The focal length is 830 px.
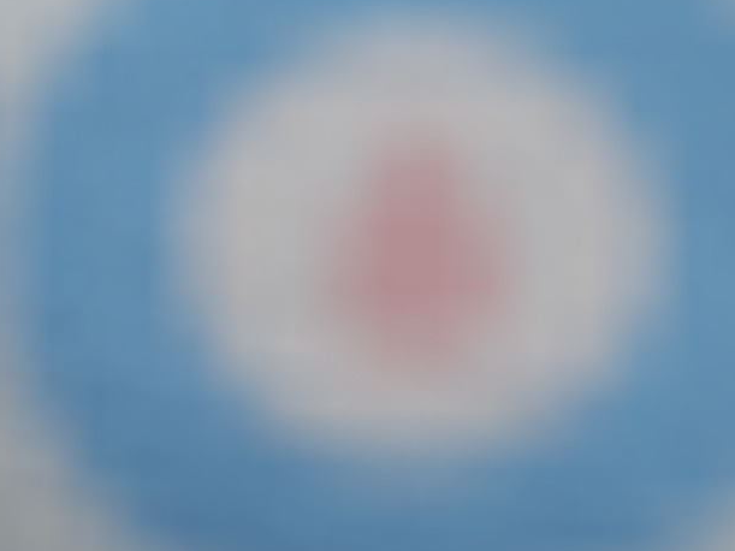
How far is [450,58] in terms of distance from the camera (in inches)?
1.95

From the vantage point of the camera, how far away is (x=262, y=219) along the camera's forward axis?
49 mm

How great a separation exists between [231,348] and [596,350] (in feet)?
0.070

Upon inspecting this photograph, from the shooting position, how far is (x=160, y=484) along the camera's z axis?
0.159 feet

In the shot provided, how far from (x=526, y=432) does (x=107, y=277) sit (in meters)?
0.026

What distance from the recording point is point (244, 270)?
4.9 cm

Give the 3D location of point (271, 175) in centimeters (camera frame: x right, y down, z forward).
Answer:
(-0.6, -0.6, 4.9)

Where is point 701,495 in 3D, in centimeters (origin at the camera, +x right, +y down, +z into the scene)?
(1.9, 1.2, 4.8)

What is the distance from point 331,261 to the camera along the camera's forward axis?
0.161ft

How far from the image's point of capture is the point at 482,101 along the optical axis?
49 mm

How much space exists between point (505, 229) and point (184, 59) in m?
0.022

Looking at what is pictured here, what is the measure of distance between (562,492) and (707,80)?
2.5cm

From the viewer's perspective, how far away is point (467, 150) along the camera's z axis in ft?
0.162

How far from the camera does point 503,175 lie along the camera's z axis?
0.049m

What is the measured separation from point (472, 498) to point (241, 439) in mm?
14

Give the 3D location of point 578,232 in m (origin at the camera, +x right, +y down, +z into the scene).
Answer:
(0.012, -0.002, 0.049)

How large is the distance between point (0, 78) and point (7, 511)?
0.026 meters

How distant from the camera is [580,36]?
4.9 cm
